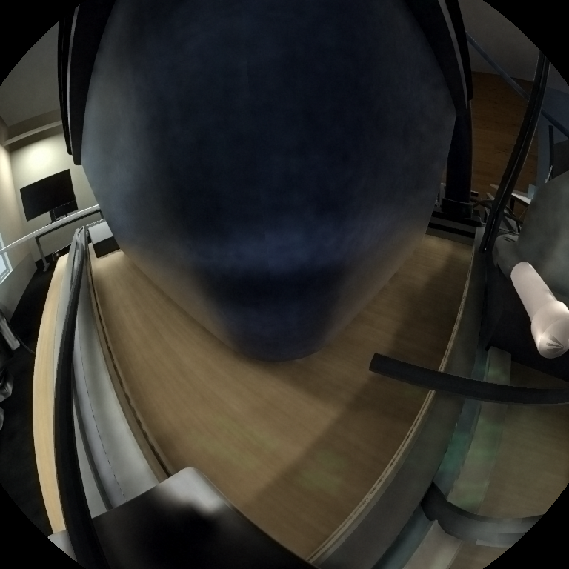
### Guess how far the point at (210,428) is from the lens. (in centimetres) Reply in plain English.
10.4 cm from the camera.

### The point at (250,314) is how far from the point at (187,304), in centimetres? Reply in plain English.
7.4 cm

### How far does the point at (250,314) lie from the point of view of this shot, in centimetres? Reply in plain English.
It's about 10.2 cm away.

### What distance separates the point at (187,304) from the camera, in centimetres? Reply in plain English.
It's roughly 15.5 cm from the lens.

